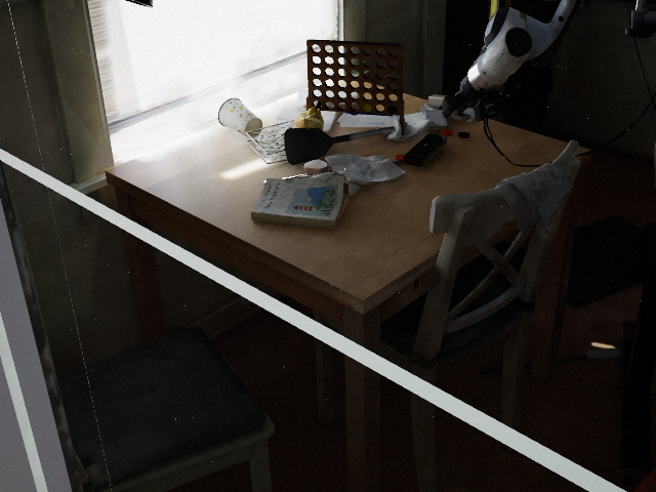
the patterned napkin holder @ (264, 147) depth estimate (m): 2.25
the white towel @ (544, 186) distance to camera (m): 1.78
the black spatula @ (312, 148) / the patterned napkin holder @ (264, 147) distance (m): 0.12
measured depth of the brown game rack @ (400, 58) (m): 2.28
